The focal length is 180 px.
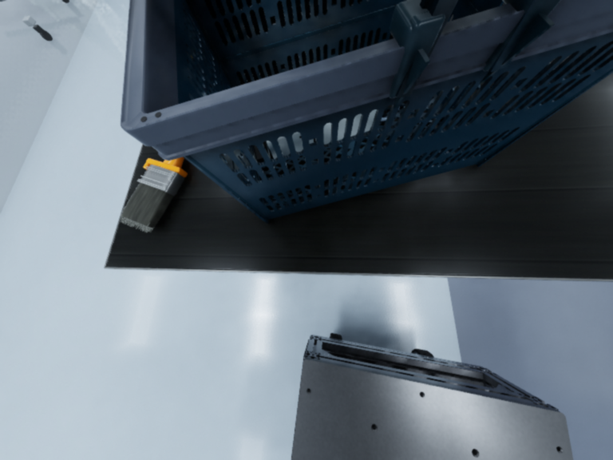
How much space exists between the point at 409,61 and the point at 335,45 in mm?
208

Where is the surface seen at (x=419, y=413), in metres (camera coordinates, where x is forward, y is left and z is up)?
(0.365, -0.233, -0.378)

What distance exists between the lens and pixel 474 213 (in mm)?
202

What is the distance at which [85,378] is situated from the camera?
33.82 inches

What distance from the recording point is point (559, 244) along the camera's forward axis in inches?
7.26

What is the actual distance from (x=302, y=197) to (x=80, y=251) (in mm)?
1574

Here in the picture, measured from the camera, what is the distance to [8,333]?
0.965 metres

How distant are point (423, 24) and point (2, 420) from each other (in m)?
1.962

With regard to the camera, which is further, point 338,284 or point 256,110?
point 338,284

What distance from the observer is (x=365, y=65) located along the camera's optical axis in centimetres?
7.0

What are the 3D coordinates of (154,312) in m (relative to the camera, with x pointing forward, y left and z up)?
(0.905, 0.776, -0.422)

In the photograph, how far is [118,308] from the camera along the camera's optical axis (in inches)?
36.67

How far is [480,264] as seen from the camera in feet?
0.616

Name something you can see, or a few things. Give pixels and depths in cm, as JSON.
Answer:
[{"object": "dark blue crate", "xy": [363, 57], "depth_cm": 7.0}]

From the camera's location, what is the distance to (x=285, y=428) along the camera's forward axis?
28.41 inches

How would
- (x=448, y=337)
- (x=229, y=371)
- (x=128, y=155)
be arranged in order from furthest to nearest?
1. (x=128, y=155)
2. (x=229, y=371)
3. (x=448, y=337)

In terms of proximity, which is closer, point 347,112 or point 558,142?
point 347,112

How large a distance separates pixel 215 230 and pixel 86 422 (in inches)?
54.04
